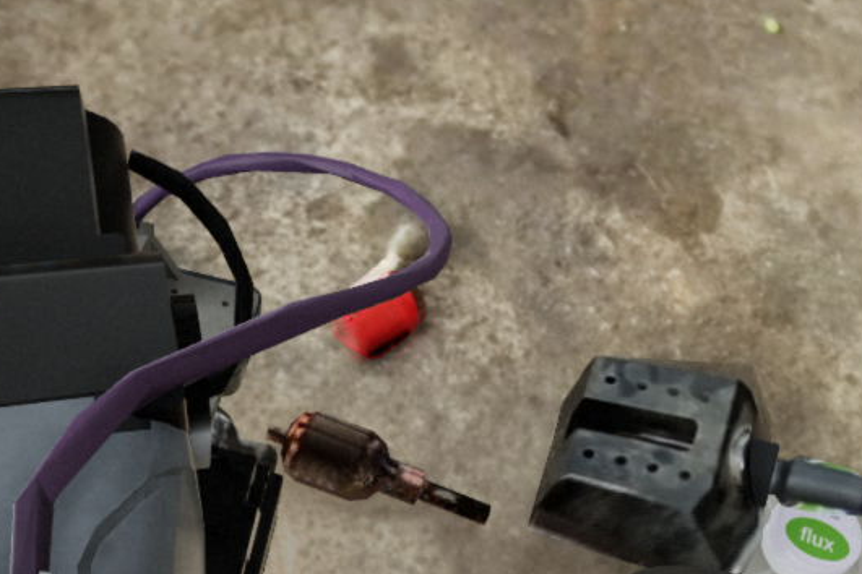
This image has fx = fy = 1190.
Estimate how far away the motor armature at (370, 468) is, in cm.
55.2
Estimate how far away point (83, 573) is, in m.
0.207
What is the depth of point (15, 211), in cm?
31.9
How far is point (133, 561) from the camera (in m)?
0.212
